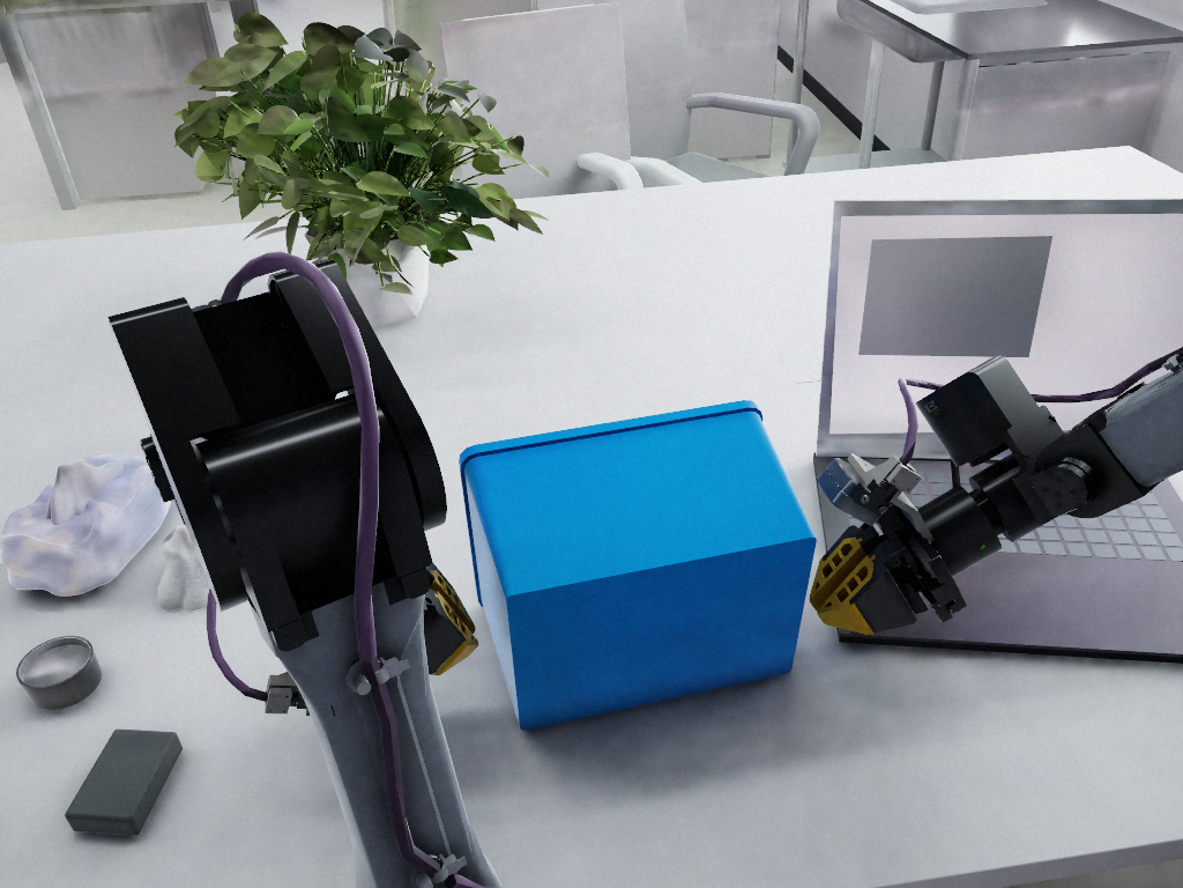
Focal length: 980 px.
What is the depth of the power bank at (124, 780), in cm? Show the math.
Physical span ≈ 5.4 cm
Edge pixels: (93, 765), (158, 798)
Span in pixels = √((158 − 93)² + (798 − 765)²) = 73 px
Depth = focal length × physical span / span in pixels = 980 × 5.4 / 73 = 72.5 cm
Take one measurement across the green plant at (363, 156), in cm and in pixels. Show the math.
Physical span ≈ 28.9 cm
Edge pixels: (305, 236), (432, 63)
Span in pixels = √((432 − 305)² + (236 − 63)²) = 215 px
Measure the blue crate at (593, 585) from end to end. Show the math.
Physical span ≈ 27.0 cm
Edge pixels: (476, 592), (808, 520)
Span in pixels = √((808 − 476)² + (592 − 520)²) = 340 px
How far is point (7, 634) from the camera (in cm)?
85.6
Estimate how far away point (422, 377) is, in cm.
118.0
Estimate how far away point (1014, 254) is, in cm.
90.1
